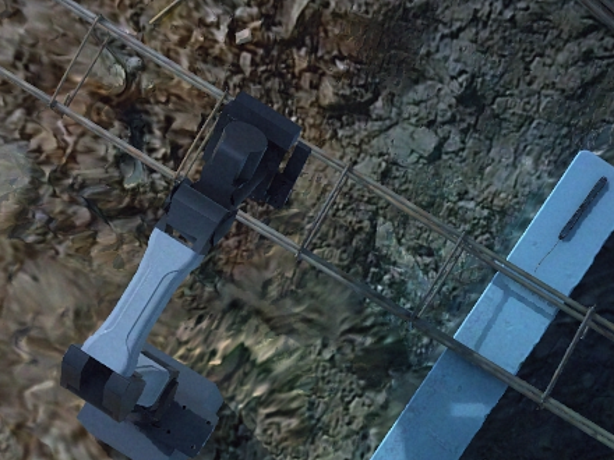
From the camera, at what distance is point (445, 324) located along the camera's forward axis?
4.635 m

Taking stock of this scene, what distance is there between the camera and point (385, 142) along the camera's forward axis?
15.333 feet

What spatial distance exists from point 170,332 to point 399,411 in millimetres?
349

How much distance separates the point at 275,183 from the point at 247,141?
0.158 m

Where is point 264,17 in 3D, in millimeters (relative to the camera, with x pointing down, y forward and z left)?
(-309, 4729, 62)

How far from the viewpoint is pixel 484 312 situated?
14.517 feet

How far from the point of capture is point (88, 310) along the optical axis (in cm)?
467.5

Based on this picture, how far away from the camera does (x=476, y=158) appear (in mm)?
4656

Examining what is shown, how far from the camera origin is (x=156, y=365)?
4.322 meters

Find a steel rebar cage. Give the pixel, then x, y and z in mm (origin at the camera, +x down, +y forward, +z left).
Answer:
(399,311), at (109, 4353, -124)

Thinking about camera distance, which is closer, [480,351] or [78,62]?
[480,351]

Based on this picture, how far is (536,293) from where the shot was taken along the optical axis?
441.7 centimetres

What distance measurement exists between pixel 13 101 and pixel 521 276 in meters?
0.825

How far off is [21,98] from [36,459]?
531 millimetres

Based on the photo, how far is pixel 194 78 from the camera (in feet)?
14.531

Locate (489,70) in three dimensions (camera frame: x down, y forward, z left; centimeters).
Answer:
(-22.9, 466.5, -26.1)
